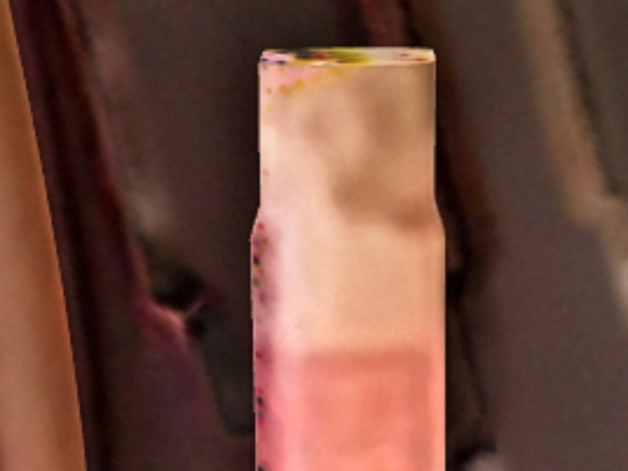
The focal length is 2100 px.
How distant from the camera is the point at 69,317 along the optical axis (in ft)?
0.64

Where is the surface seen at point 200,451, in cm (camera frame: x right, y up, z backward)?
(-1.1, -2.0, -19.7)

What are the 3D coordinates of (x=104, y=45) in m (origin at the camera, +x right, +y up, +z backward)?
(-0.019, 0.017, -0.188)

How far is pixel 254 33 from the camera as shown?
0.19 meters

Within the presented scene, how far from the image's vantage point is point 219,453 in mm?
197

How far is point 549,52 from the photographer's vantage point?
7.39 inches

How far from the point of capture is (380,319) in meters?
0.18

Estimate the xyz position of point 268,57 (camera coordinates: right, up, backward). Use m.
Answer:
(-0.004, 0.016, -0.183)

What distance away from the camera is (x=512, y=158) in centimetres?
19.0

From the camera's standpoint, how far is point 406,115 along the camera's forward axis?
17.9cm

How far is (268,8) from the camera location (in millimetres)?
187

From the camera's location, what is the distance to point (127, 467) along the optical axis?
0.20m
